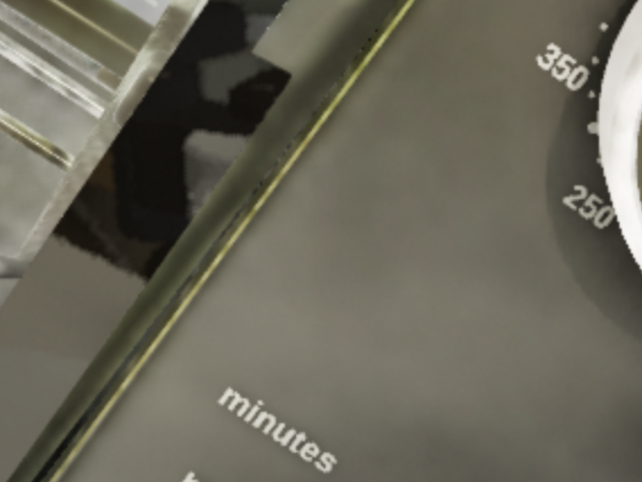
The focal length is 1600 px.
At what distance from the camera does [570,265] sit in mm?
160

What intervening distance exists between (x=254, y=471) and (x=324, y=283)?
0.077 feet

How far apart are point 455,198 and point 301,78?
1.9 cm

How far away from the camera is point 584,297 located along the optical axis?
0.161 m

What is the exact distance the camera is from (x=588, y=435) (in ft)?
0.549

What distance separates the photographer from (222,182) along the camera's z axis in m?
0.162

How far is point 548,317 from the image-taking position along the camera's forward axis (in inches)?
6.39

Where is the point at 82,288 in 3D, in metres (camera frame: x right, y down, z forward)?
(-0.025, 0.005, 0.166)

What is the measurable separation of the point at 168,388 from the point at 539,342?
39mm

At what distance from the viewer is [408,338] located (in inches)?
6.46

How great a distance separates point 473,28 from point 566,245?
0.080 ft

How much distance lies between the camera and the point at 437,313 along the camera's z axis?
163mm

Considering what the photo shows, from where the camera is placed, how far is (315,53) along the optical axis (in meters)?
0.155

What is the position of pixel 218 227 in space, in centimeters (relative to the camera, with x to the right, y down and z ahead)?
(-1.1, -0.1, 16.4)

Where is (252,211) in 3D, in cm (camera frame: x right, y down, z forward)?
(-0.7, -0.3, 16.0)

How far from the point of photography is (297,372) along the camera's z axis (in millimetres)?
166

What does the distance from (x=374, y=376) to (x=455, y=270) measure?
15mm

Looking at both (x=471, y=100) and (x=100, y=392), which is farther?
(x=100, y=392)

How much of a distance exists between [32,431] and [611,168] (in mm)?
71
